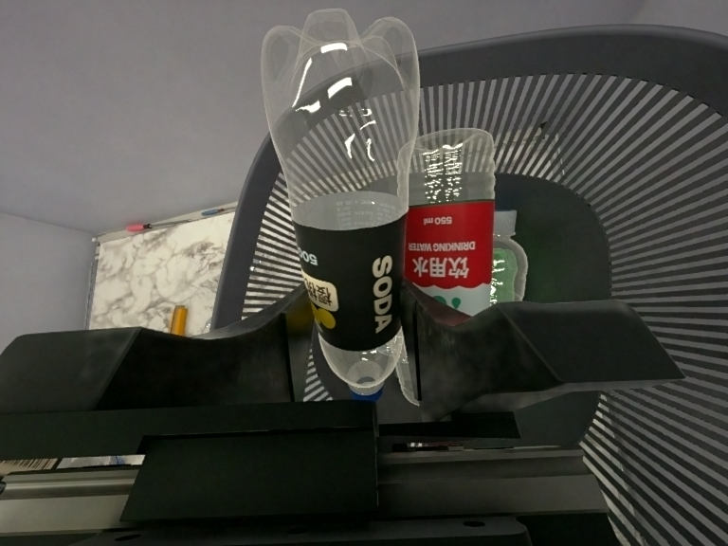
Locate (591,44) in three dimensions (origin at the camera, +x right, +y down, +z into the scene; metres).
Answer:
(0.099, -0.100, 0.105)

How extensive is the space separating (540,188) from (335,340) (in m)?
0.21

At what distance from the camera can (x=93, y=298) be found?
0.67m

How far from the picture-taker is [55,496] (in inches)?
1.29

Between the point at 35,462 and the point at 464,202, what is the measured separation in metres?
0.24

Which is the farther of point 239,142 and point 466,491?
point 239,142

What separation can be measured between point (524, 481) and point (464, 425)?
0.05 metres

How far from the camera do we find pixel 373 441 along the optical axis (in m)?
0.03

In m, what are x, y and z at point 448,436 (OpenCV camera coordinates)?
(0.025, 0.048, 0.070)

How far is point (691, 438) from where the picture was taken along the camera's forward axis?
0.11m

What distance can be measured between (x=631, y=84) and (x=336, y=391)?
0.28 m

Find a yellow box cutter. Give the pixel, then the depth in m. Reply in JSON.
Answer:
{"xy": [179, 313], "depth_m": 0.540}

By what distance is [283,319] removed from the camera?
10.0 centimetres

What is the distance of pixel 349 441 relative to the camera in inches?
1.18

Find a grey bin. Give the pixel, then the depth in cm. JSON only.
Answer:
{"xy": [634, 53], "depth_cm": 10.3}

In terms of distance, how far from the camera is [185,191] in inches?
20.43

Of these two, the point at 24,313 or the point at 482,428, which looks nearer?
the point at 482,428

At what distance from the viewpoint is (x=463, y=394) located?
0.199 ft

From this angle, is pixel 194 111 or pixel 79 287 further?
pixel 79 287

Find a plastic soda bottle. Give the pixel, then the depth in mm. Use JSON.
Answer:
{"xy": [364, 116], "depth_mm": 78}
